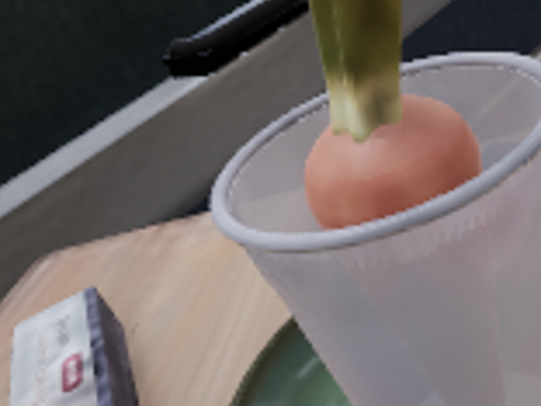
**What's the distance to the translucent plastic cup at (466,397) from the camera position, in centimetres?**
18.2 cm

**Give me the direct distance from the orange carrot at (393,137) to the translucent plastic cup at (466,397). Report lengths in centimetres.**
7.4 cm

**What is the depth value of the surface at (123,116), in centimetres?**
92.5 cm

**Which is nearer to the camera, would you say: the surface at (216,300) or the orange carrot at (393,137)?**
The orange carrot at (393,137)

**How far from the camera would you say the surface at (358,144) is, in centimetres?**
16.0 cm

**In terms of depth, which comes first from the camera: the surface at (303,373) or the surface at (192,386)?**
The surface at (303,373)

**What's the distance from my viewpoint to the surface at (189,338), in centimetres?**
40.6 cm

